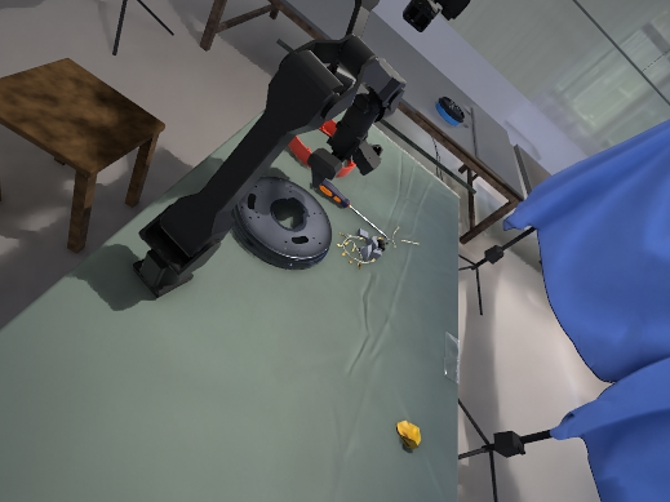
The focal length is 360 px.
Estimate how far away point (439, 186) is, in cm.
139.2
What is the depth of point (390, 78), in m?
0.588
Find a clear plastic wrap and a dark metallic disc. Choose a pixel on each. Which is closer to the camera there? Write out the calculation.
Clear plastic wrap: at (448, 361), depth ≈ 84.7 cm
Dark metallic disc: at (271, 244), depth ≈ 70.5 cm
Comparison: 70.5 < 84.7
Closer: dark metallic disc
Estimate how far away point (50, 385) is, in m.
0.429
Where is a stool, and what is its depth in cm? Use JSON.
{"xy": [60, 109], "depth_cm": 101.7}
